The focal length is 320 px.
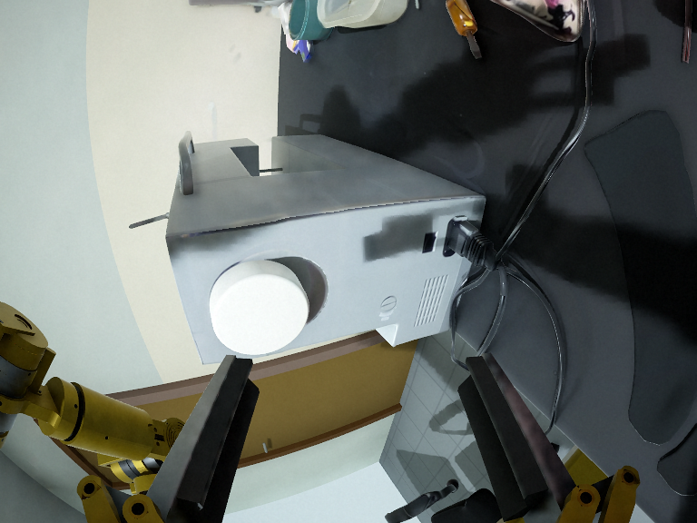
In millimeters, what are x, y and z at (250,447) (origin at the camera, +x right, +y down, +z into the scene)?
(-580, 1094, 1586)

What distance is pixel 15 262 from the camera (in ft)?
2.050

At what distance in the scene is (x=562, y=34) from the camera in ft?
0.486

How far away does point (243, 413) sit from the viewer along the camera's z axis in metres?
0.112

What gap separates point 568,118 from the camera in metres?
0.189

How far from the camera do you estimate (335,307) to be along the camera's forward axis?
26.3cm

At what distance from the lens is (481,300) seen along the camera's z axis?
31.6 centimetres

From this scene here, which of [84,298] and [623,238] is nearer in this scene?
[623,238]

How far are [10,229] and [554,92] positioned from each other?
1.282m

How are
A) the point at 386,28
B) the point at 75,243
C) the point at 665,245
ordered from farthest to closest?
1. the point at 75,243
2. the point at 386,28
3. the point at 665,245

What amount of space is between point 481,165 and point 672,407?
277mm

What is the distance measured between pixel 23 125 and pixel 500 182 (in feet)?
3.685

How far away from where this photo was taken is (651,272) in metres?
0.150

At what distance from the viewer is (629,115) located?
0.468 ft

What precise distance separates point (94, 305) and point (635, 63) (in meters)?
1.325

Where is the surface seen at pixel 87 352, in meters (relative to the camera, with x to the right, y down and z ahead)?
(-1.000, 0.349, 0.890)

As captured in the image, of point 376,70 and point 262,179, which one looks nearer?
point 262,179
